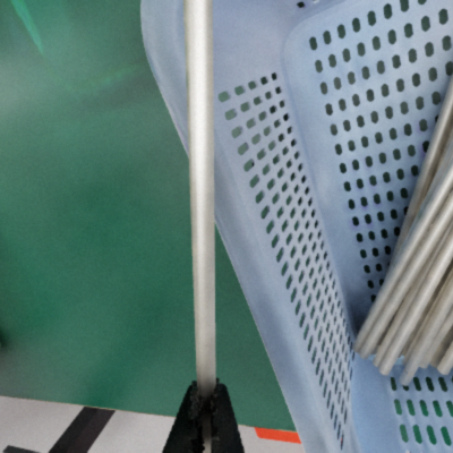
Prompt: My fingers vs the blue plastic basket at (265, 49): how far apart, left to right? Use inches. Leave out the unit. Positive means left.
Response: -1.1

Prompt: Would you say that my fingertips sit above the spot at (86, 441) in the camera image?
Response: yes

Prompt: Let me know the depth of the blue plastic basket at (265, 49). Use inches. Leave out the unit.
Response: 6.4

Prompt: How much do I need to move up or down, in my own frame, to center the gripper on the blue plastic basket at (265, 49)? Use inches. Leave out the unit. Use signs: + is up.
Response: 4.0

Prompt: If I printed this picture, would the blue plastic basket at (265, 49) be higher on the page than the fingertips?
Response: yes

